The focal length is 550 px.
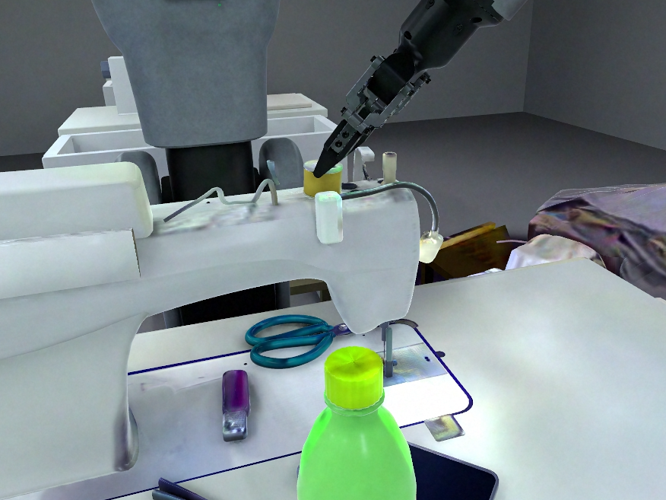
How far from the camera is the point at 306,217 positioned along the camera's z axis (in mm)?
501

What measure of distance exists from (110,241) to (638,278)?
3.777 ft

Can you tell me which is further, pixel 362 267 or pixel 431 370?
pixel 431 370

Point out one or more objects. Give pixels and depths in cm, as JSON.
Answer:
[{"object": "long thin dark strip", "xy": [188, 498], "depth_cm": 47.8}, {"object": "white rounded block", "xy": [325, 224], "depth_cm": 48.3}, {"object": "teal handled scissors", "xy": [302, 335], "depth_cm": 70.7}, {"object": "small purple stick", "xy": [233, 415], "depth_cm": 56.2}]

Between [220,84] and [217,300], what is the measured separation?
34.5 cm

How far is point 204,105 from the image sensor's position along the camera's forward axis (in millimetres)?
723

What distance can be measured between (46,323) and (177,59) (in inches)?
14.98

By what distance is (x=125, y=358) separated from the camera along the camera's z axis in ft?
1.631

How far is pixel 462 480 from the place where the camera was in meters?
0.476

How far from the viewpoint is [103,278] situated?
45.0 centimetres

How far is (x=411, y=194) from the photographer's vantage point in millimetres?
535

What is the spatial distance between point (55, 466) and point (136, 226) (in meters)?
0.237

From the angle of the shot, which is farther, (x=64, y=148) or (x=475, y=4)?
(x=64, y=148)

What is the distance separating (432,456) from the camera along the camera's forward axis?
1.651 ft

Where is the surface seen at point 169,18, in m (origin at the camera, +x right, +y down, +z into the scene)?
(-0.197, -0.279, 0.659)

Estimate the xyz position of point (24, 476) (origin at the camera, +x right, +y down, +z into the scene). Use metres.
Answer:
(-0.273, 0.199, 0.500)

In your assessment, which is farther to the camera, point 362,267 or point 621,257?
point 621,257

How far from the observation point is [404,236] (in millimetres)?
528
